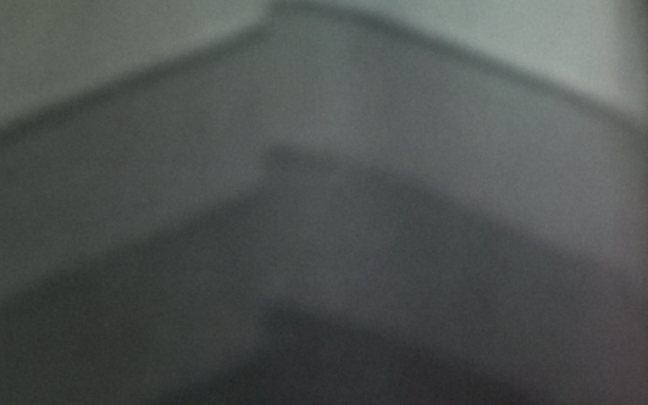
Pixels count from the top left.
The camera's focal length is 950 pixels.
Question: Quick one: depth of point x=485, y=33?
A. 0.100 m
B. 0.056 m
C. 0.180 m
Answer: A.

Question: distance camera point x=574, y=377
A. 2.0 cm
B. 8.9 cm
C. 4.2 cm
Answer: B.

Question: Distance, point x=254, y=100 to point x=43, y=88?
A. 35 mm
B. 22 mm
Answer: B.

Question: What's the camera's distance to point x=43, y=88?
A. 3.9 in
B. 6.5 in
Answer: A.

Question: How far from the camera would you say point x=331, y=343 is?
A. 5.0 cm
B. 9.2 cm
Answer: B.

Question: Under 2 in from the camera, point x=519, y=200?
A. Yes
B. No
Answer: B.

